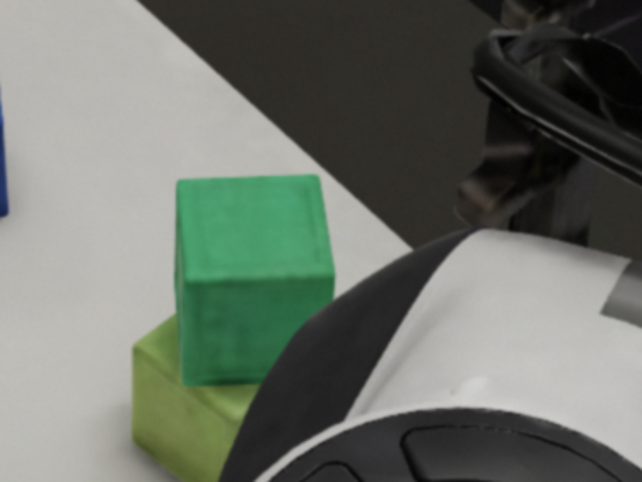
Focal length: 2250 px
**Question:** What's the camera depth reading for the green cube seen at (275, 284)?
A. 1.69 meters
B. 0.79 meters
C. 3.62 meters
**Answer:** B

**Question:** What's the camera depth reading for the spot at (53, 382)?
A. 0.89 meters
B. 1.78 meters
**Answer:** A

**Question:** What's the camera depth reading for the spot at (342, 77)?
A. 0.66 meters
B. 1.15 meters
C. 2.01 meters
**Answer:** C

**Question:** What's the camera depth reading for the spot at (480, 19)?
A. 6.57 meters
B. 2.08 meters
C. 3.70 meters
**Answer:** B

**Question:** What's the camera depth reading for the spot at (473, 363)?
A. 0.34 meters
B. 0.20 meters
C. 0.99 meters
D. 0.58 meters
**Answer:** A

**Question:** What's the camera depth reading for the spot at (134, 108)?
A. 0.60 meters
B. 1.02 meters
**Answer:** B

